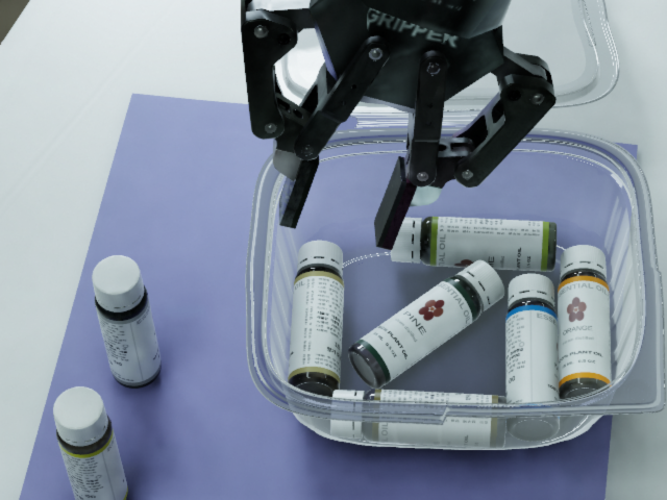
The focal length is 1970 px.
Prompt: What is the distance between the white bottle at (316, 363) and the spot at (220, 275), measured point to point in millimetres? Tell me briefly.
Response: Best guess: 87 mm.

Prompt: What is the distance between the spot at (3, 414) and the spot at (163, 271), measured point to point in millimetres? Tell me briefly.
Response: Best guess: 105 mm.

Prompt: What is the distance between the spot at (128, 34) and the spot at (216, 456), measured point to point in millimetres? Tell me briefly.
Response: Best guess: 263 mm.

Prompt: What is the distance between the spot at (577, 464) and the spot at (154, 32), measured point to point in millimetres? Tell me briefly.
Response: Best guess: 335 mm.

Prompt: What's the z-distance of the white bottle at (316, 363) from the camera in millimetres? Tell me briefly.
Response: About 891 mm from the camera.

Prompt: Let me know how far beyond the spot at (577, 464) the spot at (154, 32) sits along the viewing direction. [millimetres] Tell me briefly.
Response: That's about 160 mm.

Prompt: What's the depth to the spot at (220, 275) in millimetres? Tell me briefly.
Response: Around 953 mm.

Prompt: When you look at this picture and think about how far things are from the camera, which would you say is nearer, the spot at (128, 34) or the spot at (216, 456)? Tell me briefly.
Response: That would be the spot at (216, 456).

